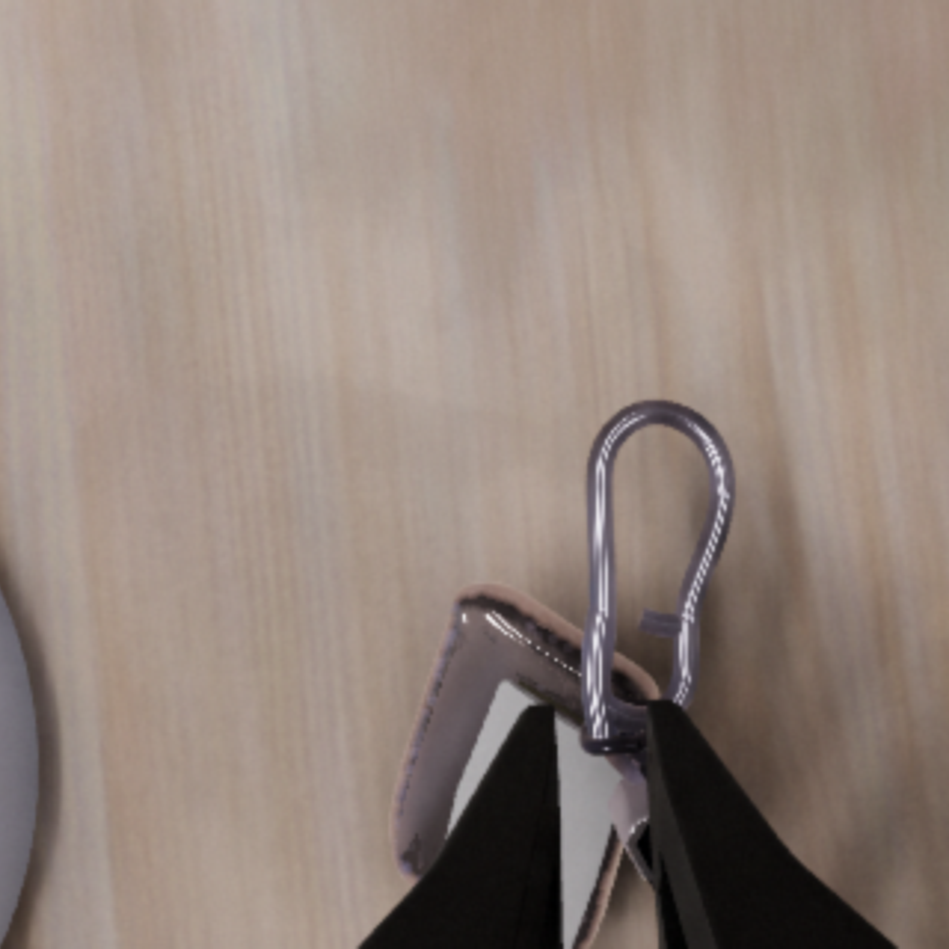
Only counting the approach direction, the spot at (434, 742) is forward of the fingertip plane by 45 mm.
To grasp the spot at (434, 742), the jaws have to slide left.
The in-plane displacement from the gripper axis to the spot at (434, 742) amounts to 26 mm to the left and 42 mm down.
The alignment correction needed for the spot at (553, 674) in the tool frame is 6 mm to the left and 24 mm down.
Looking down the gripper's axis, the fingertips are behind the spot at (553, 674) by 40 mm.
